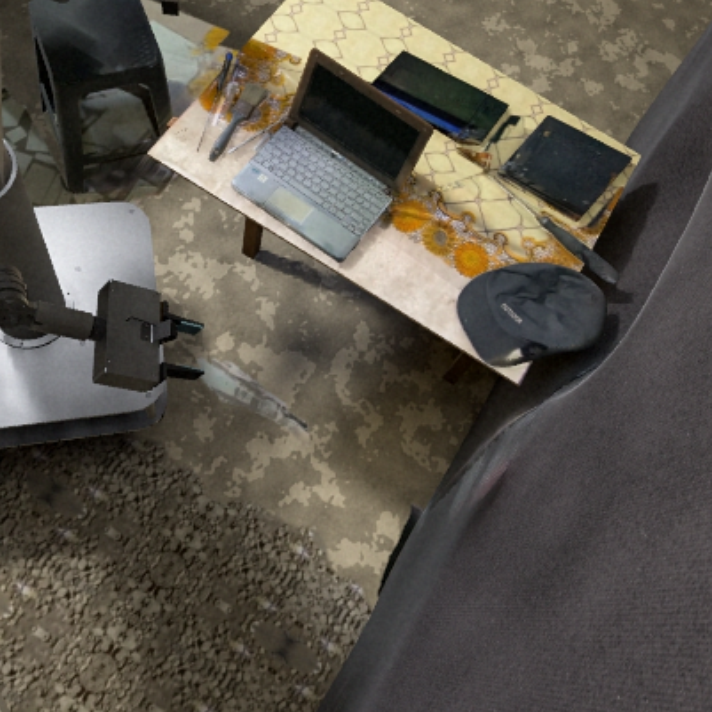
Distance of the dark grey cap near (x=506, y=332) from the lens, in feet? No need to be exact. 5
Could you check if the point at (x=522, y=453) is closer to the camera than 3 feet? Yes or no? No.
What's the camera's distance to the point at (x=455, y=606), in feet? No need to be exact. 4
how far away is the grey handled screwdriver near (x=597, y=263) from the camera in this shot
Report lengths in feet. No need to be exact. 5
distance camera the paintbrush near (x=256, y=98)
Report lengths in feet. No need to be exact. 5
